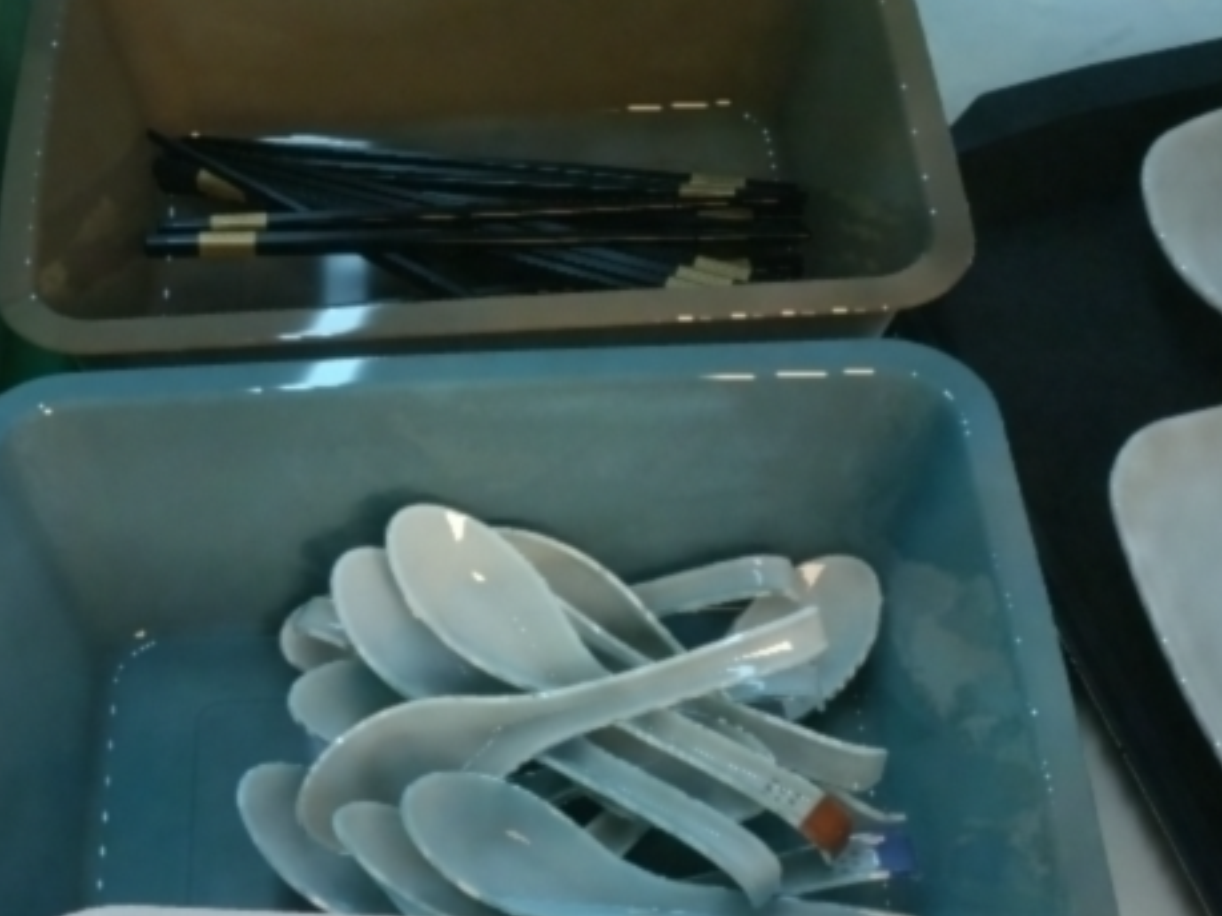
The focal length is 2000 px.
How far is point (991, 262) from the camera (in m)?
0.723
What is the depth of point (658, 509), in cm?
61.7
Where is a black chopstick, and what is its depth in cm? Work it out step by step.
Position in the image: (251, 243)
Edge pixels: (144, 246), (811, 234)
Size in the image = sqrt((811 - 144)^2 + (246 - 234)^2) = 667 px
Real size: about 23.9 cm
Depth = focal length * real size / size in the image = 2000 * 23.9 / 667 = 71.7 cm
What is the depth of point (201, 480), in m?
0.610
